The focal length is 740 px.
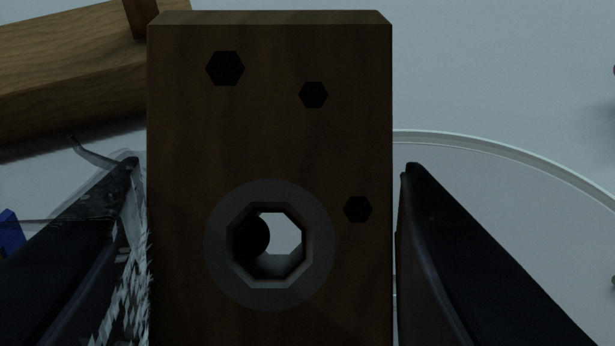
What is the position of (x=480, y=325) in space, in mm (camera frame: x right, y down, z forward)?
(14, 12, 59)

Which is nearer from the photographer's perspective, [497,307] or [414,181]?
[497,307]

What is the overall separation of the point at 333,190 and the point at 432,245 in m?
0.017

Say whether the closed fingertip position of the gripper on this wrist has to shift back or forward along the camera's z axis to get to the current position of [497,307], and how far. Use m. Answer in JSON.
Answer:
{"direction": "back", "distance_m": 0.028}

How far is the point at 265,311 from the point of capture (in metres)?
0.084

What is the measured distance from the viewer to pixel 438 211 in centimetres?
7.6

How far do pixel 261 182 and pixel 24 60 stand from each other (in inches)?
12.84

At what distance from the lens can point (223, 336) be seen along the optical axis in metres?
0.084

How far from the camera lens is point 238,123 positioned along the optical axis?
8.4 centimetres

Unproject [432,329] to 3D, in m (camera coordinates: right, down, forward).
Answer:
(0.011, 0.014, 0.066)

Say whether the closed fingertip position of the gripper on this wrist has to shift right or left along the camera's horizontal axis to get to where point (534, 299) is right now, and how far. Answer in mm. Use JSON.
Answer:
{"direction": "right", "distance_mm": 23}

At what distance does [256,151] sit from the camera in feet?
0.276

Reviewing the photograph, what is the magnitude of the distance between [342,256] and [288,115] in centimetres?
1.7

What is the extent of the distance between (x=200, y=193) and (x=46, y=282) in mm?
24

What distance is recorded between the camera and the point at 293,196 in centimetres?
8.4

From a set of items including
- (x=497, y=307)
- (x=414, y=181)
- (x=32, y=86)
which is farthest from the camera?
(x=32, y=86)

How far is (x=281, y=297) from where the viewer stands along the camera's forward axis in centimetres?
8.4

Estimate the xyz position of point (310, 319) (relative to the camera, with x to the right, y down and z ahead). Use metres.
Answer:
(0.000, 0.017, 0.084)

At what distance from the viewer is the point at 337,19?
0.085 metres

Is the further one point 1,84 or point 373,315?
point 1,84

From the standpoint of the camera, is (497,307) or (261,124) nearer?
(497,307)

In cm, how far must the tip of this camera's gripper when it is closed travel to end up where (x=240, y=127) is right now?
1.1

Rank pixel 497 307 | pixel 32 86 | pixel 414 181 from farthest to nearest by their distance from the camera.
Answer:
1. pixel 32 86
2. pixel 414 181
3. pixel 497 307

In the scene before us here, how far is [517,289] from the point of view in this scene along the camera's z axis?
63mm

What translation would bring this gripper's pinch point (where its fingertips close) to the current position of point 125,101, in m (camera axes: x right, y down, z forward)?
(-0.088, -0.040, 0.284)

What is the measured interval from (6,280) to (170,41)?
33 millimetres
